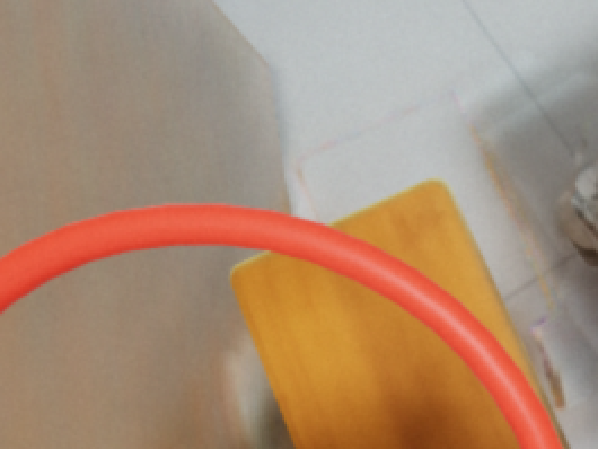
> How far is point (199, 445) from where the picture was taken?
Somewhere near 18.2 inches.
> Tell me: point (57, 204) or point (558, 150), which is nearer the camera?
Point (57, 204) is nearer the lens.
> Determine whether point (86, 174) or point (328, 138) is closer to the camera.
Closer: point (86, 174)
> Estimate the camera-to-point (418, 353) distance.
16.4 inches.
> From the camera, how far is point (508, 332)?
About 15.5 inches.
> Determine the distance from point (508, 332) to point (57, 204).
Around 11.0 inches, point to point.
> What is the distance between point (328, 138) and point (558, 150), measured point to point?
roughly 10.8 inches
